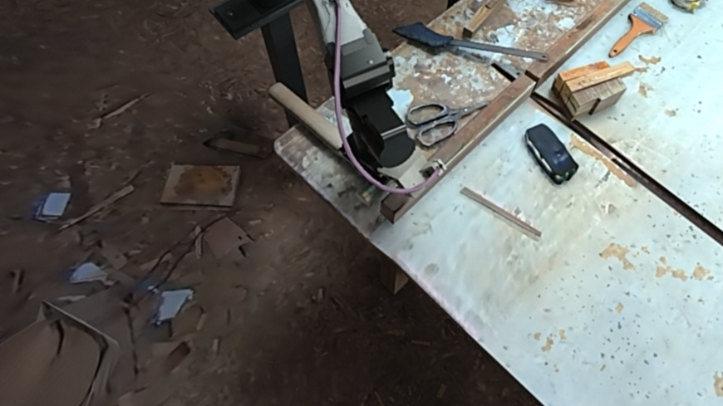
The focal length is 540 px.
<question>The stained board scrap at (223, 183) — real length?</question>
<answer>217 mm</answer>
<question>Measure how far the black case at (558, 156) and the long brown wooden beam at (454, 149) are from each other.</question>
<answer>196 mm</answer>
<question>Which of the long brown wooden beam at (454, 149) and the stained board scrap at (223, 183) is at the greater distance from the camera?</question>
<answer>the stained board scrap</answer>
<question>From the camera, how far is the black case?</question>
<answer>979 mm</answer>
